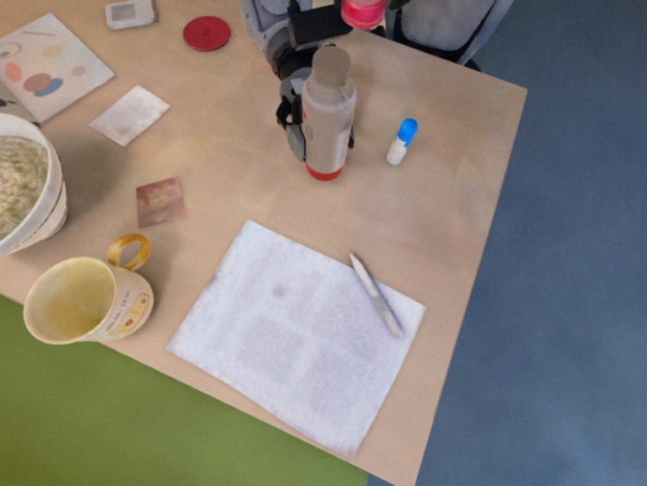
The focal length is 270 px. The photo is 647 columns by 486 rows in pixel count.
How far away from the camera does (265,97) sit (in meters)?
0.497

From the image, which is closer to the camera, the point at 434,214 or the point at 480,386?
the point at 434,214

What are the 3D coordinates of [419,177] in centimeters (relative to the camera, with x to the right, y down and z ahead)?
(16.5, -11.0, 45.5)

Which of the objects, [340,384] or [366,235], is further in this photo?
[366,235]

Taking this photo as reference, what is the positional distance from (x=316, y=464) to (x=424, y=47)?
115.6 centimetres

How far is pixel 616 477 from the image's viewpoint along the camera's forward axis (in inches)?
37.42

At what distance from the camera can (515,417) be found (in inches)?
39.38

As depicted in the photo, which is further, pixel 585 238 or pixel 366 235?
pixel 585 238

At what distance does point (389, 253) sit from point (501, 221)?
43.70 inches

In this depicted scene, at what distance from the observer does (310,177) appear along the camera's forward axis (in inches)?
17.70

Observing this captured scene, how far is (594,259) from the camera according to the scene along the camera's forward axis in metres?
1.196

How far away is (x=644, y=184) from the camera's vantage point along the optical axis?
4.334ft

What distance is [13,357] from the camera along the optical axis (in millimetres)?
612

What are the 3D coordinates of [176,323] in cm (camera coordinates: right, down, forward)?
(-20.2, 11.2, 37.6)

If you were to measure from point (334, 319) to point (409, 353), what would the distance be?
4.48 inches

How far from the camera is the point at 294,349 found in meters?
0.367

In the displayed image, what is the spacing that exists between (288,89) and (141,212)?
0.957ft
